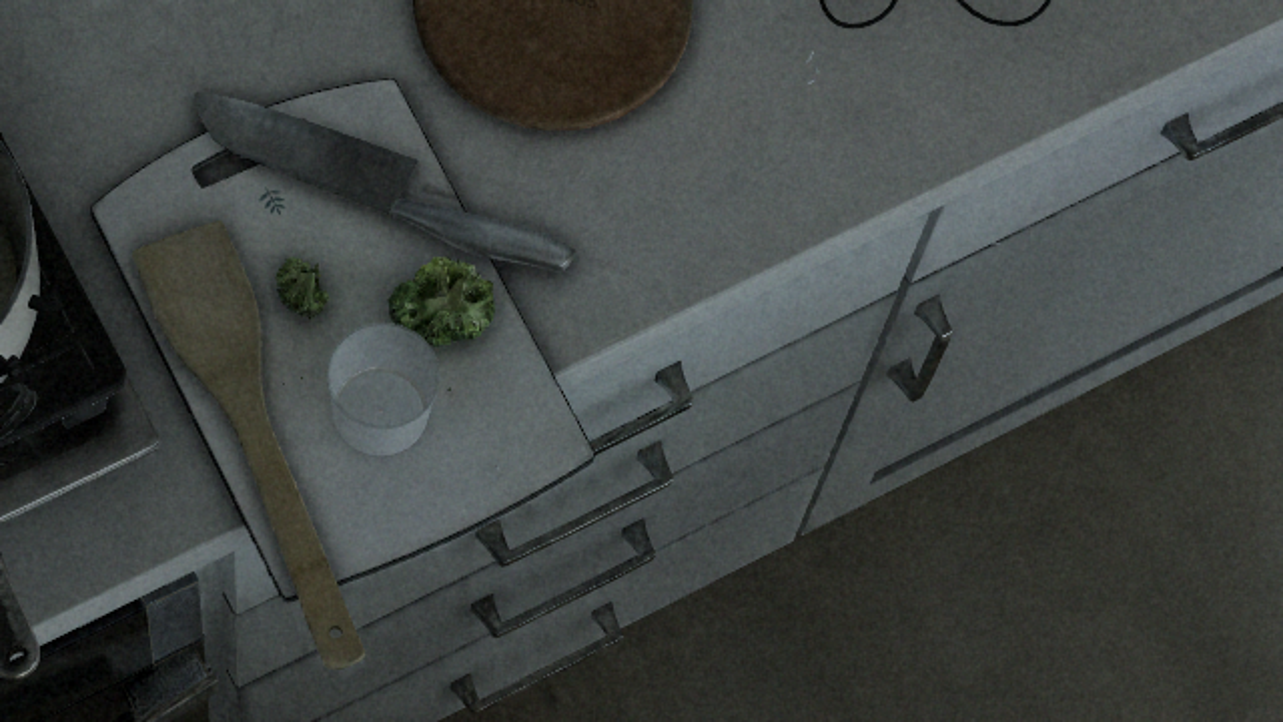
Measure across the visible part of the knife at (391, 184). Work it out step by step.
Actual span ≈ 26.3 cm
Opposite edges: (194, 102), (571, 260)
Span in pixels = √((571 - 194)² + (260 - 102)²) = 409 px
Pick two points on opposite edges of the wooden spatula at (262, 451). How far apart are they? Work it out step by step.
Actual span ≈ 29.8 cm
Opposite edges: (176, 234), (348, 665)
Span in pixels = √((348 - 176)² + (665 - 234)²) = 464 px
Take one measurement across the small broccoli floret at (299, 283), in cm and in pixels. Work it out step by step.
Actual span ≈ 4.3 cm
Opposite edges: (290, 256), (311, 318)
Span in pixels = √((311 - 290)² + (318 - 256)²) = 65 px
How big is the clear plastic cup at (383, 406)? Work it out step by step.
Actual span ≈ 8.3 cm
Opposite edges: (383, 323), (383, 455)
Span in pixels = 455 - 323 = 132 px
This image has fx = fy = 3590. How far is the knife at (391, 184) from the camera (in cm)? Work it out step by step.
Distance from the camera = focal length × actual span / span in pixels = 3590 × 26.3 / 409 = 230.8 cm
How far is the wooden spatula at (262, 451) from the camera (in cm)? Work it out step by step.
Distance from the camera = focal length × actual span / span in pixels = 3590 × 29.8 / 464 = 230.6 cm
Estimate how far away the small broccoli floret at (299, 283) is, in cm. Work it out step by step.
Distance from the camera = focal length × actual span / span in pixels = 3590 × 4.3 / 65 = 237.5 cm
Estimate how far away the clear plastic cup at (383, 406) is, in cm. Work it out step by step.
Distance from the camera = focal length × actual span / span in pixels = 3590 × 8.3 / 132 = 225.7 cm
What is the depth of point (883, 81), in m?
2.358
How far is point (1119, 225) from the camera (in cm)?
275.4
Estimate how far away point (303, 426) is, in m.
2.227
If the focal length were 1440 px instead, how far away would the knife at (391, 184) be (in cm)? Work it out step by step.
Distance from the camera = focal length × actual span / span in pixels = 1440 × 26.3 / 409 = 92.6 cm
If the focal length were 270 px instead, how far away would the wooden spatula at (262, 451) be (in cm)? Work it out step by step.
Distance from the camera = focal length × actual span / span in pixels = 270 × 29.8 / 464 = 17.3 cm
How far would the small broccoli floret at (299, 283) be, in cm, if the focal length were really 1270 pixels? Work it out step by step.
Distance from the camera = focal length × actual span / span in pixels = 1270 × 4.3 / 65 = 84.0 cm
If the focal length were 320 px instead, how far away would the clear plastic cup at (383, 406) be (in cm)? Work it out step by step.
Distance from the camera = focal length × actual span / span in pixels = 320 × 8.3 / 132 = 20.1 cm
